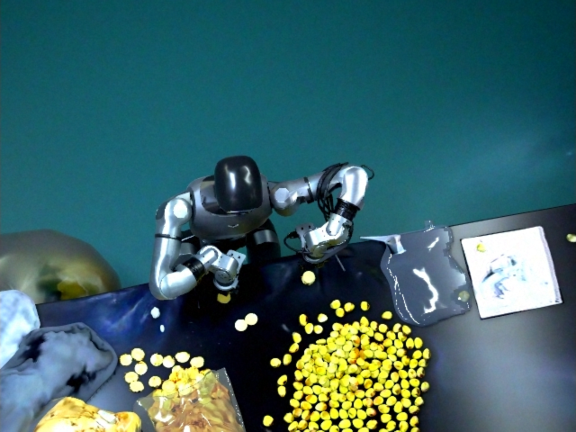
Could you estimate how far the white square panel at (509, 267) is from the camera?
The white square panel at (509, 267) sits about 3.07 m away.
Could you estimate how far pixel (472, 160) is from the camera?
Pixel (472, 160) sits about 4.09 m away.
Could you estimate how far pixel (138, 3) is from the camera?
Pixel (138, 3) sits about 4.30 m away.
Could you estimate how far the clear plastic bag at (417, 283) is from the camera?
The clear plastic bag at (417, 283) sits about 2.99 m away.
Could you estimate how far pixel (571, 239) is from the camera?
Pixel (571, 239) sits about 3.11 m away.
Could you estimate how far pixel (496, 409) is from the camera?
Pixel (496, 409) sits about 2.89 m away.
